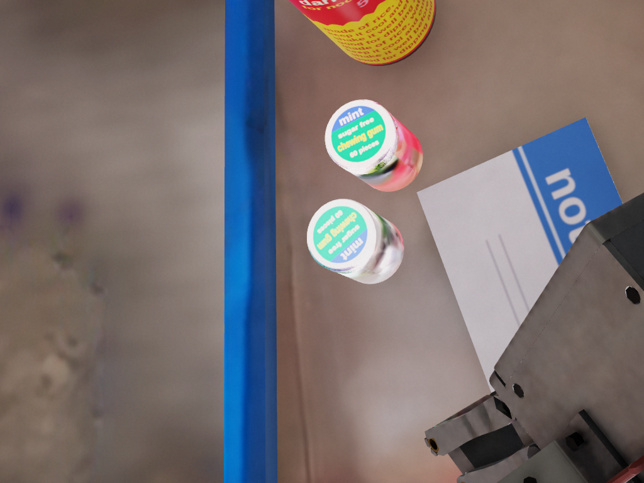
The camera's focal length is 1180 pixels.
Operator: Judging by depth only, is the chewing gum tub at column 374, row 149 nearer to the viewer than the point at column 538, row 353?
A) Yes B) No
Robot: B) No
Operator: Can you tell how far the point at column 562, row 292 is from the camera?
A) 164 millimetres B) 289 millimetres C) 507 millimetres
Robot: B) 289 millimetres
Operator: Between the point at column 514, row 431 and the point at column 563, row 146, which is nearer the lens?
A) the point at column 514, row 431 B) the point at column 563, row 146
Robot: A) the point at column 514, row 431
Operator: At what distance from the camera does the point at column 363, row 109 appear?
A) 495 millimetres B) 830 millimetres
Robot: B) 830 millimetres
Operator: need distance the point at column 355, row 240 to the chewing gum tub at column 374, row 149
A) 128 millimetres B) 65 millimetres
Robot: B) 65 millimetres
Operator: Would you say the point at column 355, row 240 sits under 1000 millimetres away from the camera?
A) No B) Yes
Robot: B) Yes
Operator: From where this photo was taken, how far away is the point at column 472, row 313?
A) 850 millimetres B) 1252 millimetres
Robot: A) 850 millimetres
